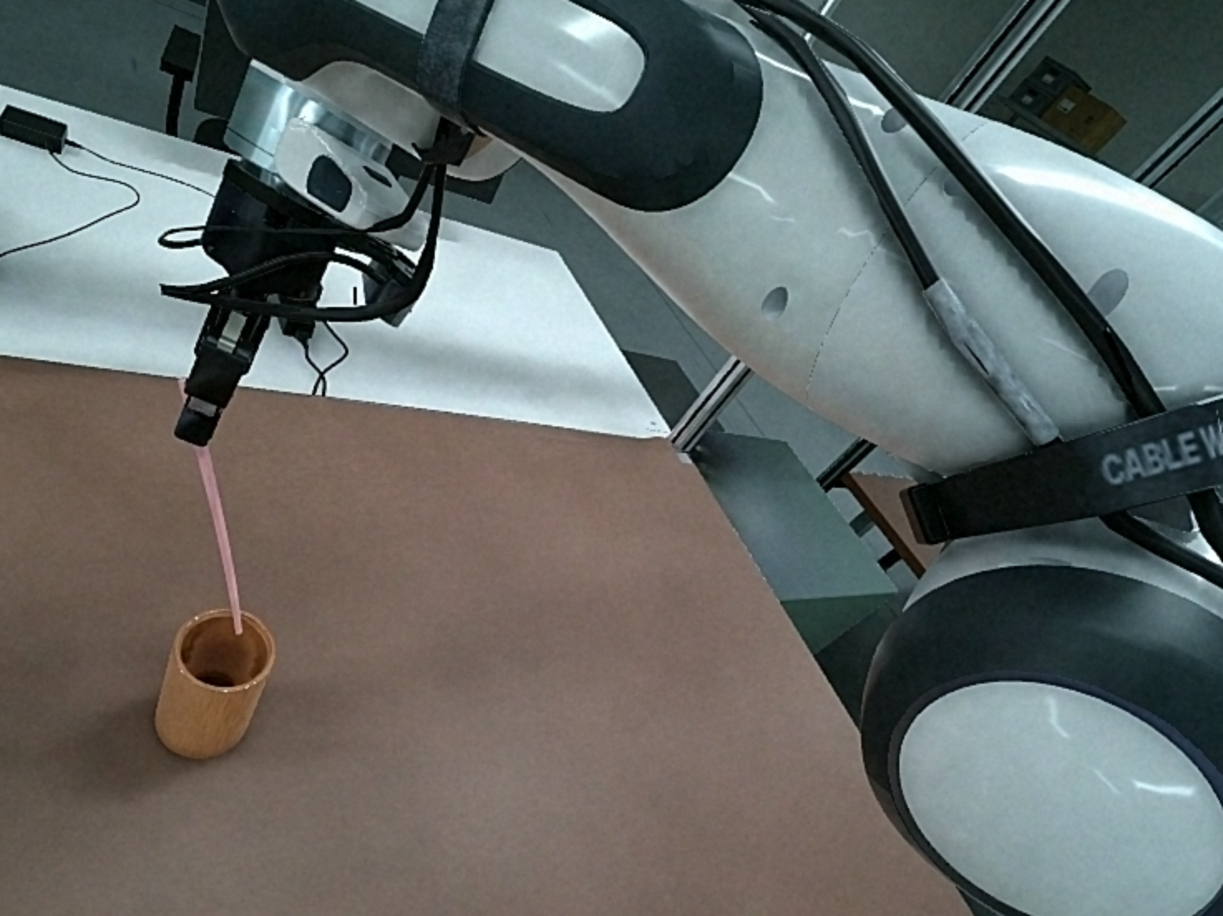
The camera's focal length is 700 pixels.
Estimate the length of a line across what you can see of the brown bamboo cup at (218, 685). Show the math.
Actual size ≈ 8.2 cm
Edge pixels: (167, 664), (257, 701)
Size in the image = sqrt((257 - 167)^2 + (701 - 664)^2) = 97 px
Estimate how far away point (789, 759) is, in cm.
100.6
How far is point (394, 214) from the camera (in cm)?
39.9
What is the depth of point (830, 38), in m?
0.21
